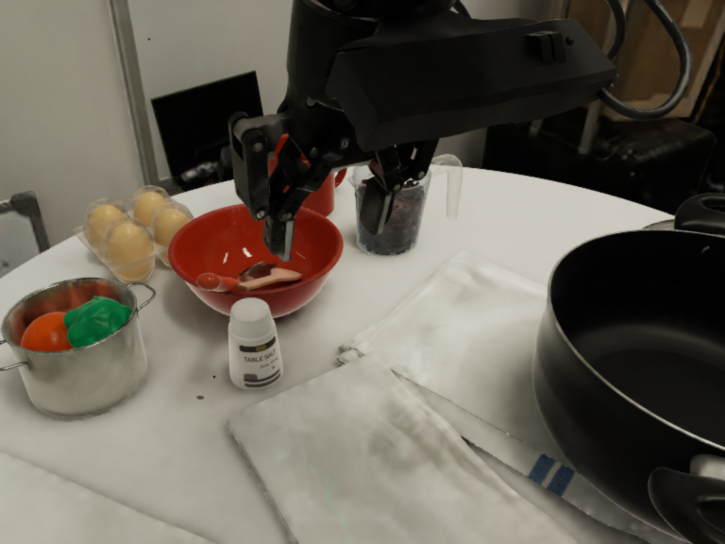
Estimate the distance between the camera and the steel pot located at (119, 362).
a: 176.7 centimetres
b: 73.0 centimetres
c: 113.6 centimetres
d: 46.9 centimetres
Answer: d
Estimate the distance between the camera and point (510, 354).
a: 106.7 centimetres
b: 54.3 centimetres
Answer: b
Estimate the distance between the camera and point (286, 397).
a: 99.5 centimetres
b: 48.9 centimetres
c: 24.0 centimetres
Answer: b
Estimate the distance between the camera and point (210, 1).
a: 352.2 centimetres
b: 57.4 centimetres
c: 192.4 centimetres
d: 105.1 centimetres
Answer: d
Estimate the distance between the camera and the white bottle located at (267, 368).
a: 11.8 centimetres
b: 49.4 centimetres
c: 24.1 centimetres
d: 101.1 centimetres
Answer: b
